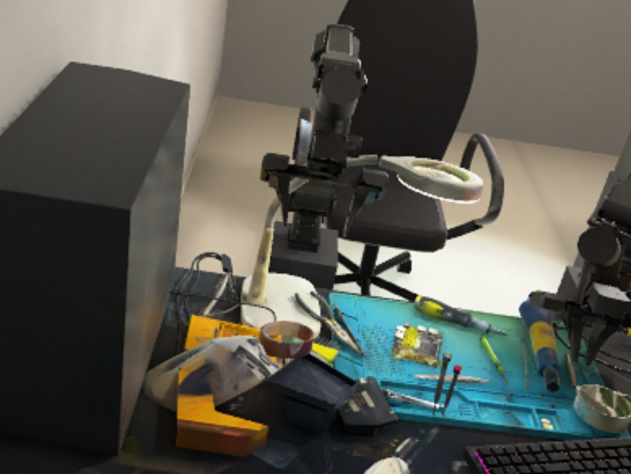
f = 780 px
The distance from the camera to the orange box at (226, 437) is one hundred five centimetres.
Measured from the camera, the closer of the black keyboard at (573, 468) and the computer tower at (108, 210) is the computer tower.
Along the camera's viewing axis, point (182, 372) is one hundred thirteen centimetres out.
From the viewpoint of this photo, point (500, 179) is two hundred sixteen centimetres away.
